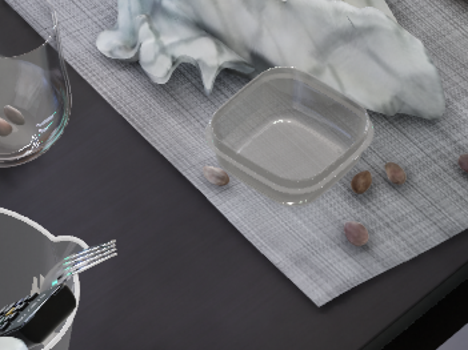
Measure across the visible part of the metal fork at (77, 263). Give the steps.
Physical size ≈ 5.0 cm
Edges: (42, 282), (114, 243)
Size in pixels = √((114 − 42)² + (282 − 243)²) = 82 px
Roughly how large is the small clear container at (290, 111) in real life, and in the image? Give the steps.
Physical size ≈ 9.0 cm
Edges: (231, 97), (346, 173)
Size in pixels = √((346 − 231)² + (173 − 97)²) = 138 px
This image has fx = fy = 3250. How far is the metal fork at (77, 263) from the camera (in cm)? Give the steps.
Depth = focal length × physical size ÷ size in pixels = 3250 × 5.0 ÷ 82 = 198.2 cm
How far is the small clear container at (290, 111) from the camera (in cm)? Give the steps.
Depth = focal length × physical size ÷ size in pixels = 3250 × 9.0 ÷ 138 = 212.0 cm
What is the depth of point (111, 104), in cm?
214.7
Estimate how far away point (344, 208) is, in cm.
207.6
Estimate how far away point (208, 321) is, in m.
2.008
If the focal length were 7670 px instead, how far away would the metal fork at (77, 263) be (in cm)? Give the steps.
Depth = focal length × physical size ÷ size in pixels = 7670 × 5.0 ÷ 82 = 467.7 cm
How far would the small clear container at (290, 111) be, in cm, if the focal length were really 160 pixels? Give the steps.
Depth = focal length × physical size ÷ size in pixels = 160 × 9.0 ÷ 138 = 10.4 cm
